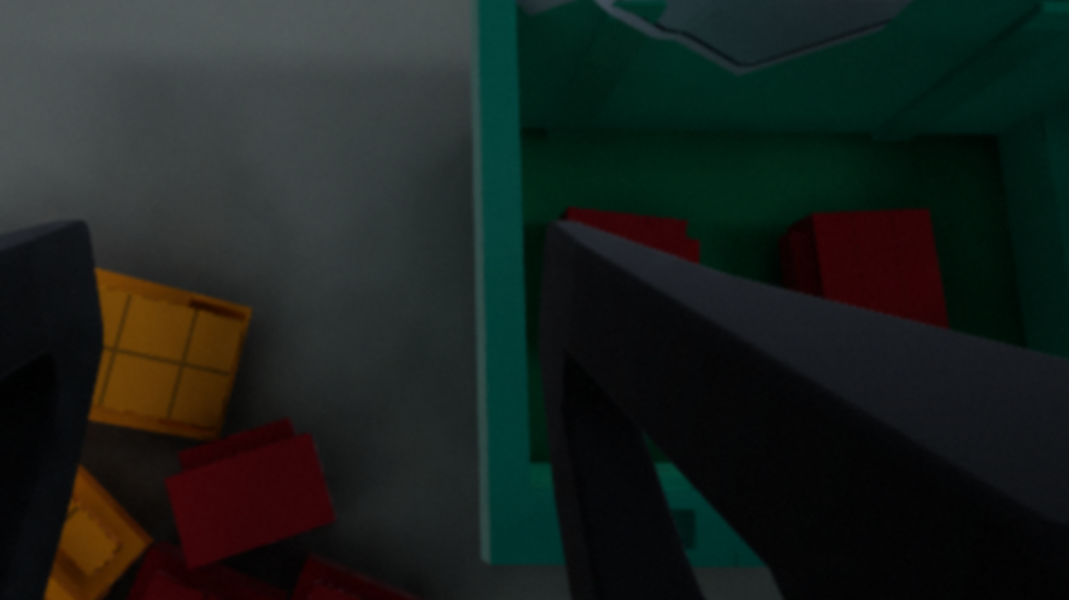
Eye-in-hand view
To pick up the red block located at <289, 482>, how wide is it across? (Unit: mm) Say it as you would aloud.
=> thirty-two millimetres
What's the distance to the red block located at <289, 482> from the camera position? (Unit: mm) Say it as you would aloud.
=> two hundred twenty-seven millimetres
